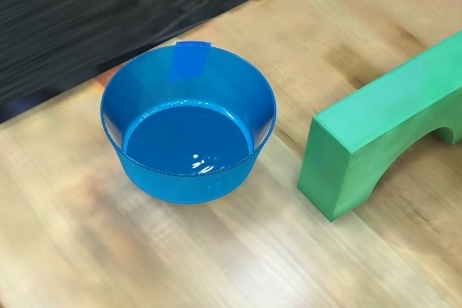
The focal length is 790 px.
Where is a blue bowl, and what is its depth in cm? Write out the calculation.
Position in the image: (189, 150)
Edge pixels: (157, 48), (229, 192)
Size in pixels = √((229 - 157)² + (192 - 48)²) = 161 px
Real size ≈ 11.9 cm
Distance = focal length × real size / size in pixels = 790 × 11.9 / 161 = 58.4 cm
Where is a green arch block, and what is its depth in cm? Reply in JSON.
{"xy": [393, 114], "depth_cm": 49.3}
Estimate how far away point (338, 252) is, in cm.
52.7
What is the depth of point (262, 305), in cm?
50.6
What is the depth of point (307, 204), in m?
0.55
